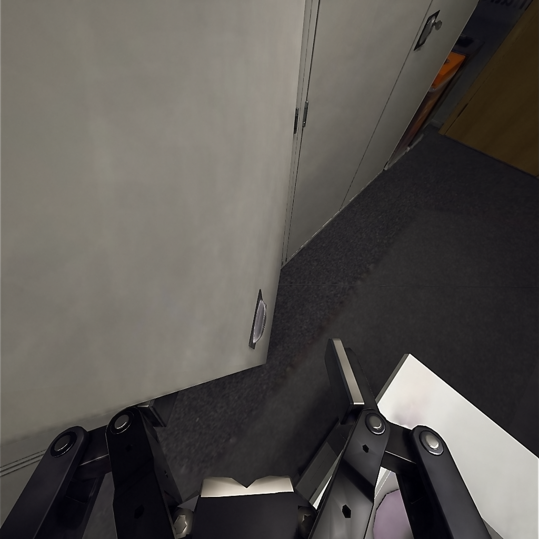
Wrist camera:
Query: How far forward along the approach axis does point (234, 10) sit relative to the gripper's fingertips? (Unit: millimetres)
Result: Close to 36 mm.
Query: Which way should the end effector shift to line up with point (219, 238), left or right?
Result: Confirmed: left.
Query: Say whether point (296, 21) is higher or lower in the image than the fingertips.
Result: Point (296, 21) is higher in the image.
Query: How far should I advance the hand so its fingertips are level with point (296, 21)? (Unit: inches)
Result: Still 13.7 in.
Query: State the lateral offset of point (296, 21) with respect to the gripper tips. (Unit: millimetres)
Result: Best guess: 47 mm to the right.
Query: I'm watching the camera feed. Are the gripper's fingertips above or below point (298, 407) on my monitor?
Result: In the image, the gripper's fingertips are above point (298, 407).
